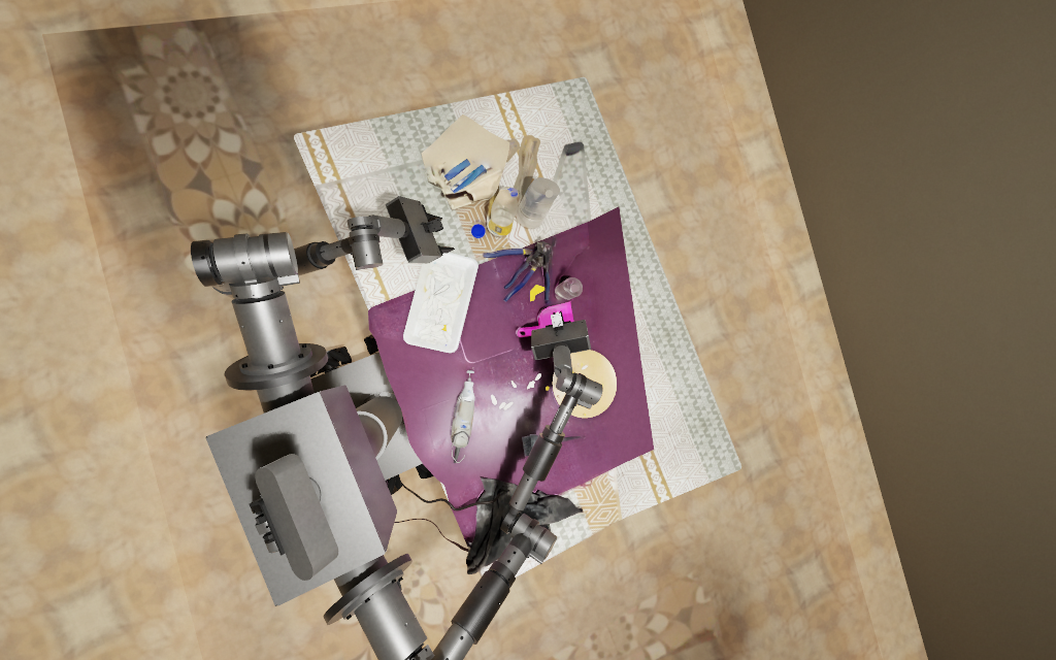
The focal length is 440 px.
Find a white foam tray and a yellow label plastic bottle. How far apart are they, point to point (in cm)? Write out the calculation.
White foam tray: pixel (468, 269), depth: about 131.1 cm
Yellow label plastic bottle: pixel (500, 206), depth: about 126.8 cm
Offset in the image plane: about 20.2 cm
Depth offset = 131.1 - 126.8 = 4.3 cm
Distance = sqrt(offset in the image plane^2 + depth offset^2) = sqrt(20.2^2 + 4.3^2) = 20.7 cm
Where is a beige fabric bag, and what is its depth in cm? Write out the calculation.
Location: (457, 154)
Edge pixels: (440, 135), (495, 192)
Size in the image = sqrt((495 - 440)^2 + (192 - 135)^2) = 79 px
Physical size: about 24.3 cm
Distance from the camera = focal length * physical size / size in the image = 440 * 24.3 / 79 = 135.3 cm
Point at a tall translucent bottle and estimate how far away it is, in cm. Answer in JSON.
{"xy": [532, 206], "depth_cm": 130.0}
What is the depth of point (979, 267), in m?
1.845
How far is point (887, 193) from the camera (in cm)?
211.5
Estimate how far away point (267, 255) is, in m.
0.715
